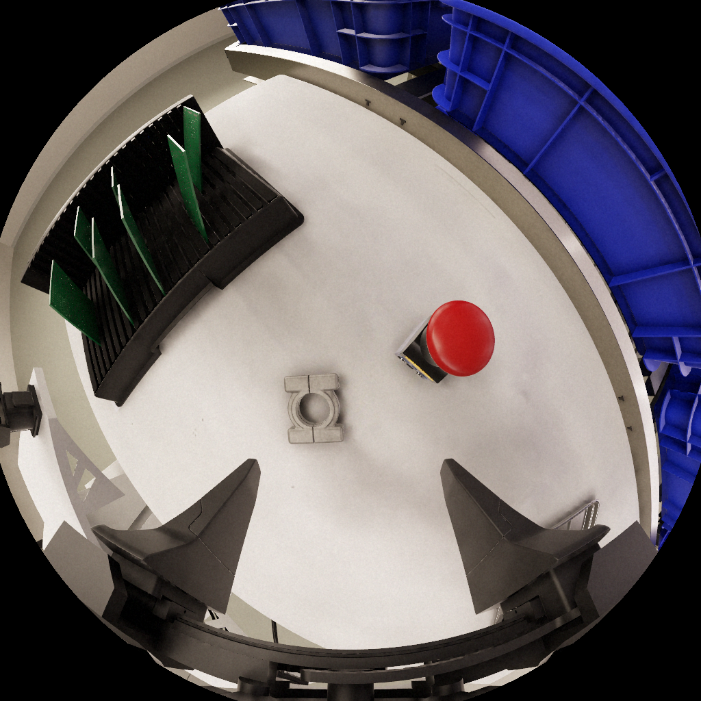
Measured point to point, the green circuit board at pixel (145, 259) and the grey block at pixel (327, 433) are 17 centimeters apart.
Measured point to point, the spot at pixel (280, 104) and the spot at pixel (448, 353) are 36 centimeters apart.
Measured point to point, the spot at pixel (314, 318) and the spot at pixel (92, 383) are 22 centimeters apart.
